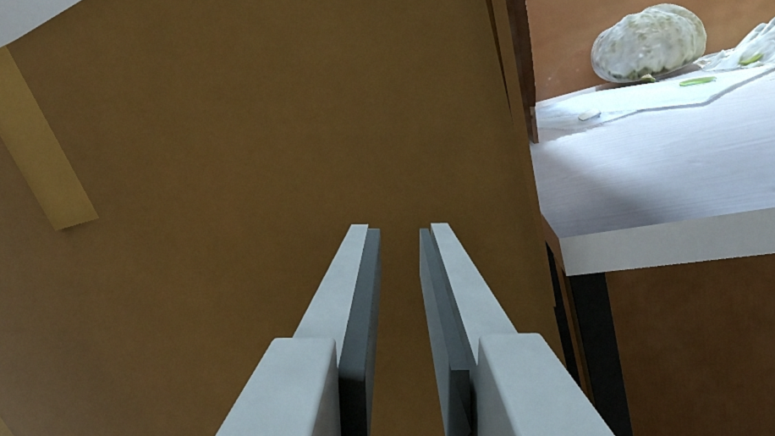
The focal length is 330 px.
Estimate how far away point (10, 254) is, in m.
0.207
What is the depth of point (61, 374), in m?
0.236
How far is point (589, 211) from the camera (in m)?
0.153
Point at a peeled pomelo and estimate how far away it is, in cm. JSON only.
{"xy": [682, 35], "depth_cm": 39.5}
